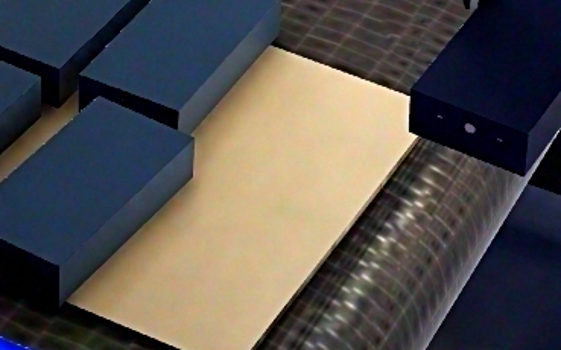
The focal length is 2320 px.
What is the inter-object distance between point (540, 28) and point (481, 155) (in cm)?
9.2

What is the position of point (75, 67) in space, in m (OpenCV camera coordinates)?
(-0.140, -0.073, 1.592)

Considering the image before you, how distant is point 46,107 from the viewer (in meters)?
1.592

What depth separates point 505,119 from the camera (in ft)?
4.347

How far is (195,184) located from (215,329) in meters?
0.138

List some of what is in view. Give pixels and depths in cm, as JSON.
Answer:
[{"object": "cardboard sheet", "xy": [250, 166], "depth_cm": 155.9}, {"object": "dark blue box", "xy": [502, 64], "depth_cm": 135.9}]

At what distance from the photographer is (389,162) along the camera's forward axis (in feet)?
5.159

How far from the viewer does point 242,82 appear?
1628 millimetres

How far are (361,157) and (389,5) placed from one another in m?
0.191

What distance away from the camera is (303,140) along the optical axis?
1.584m

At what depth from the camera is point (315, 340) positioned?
56.93 inches

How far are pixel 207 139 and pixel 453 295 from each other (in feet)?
0.649

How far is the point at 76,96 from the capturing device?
160.4 centimetres

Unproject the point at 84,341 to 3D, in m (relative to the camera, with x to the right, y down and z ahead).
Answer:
(-0.121, 0.102, 1.430)

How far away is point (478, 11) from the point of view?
139.3 cm
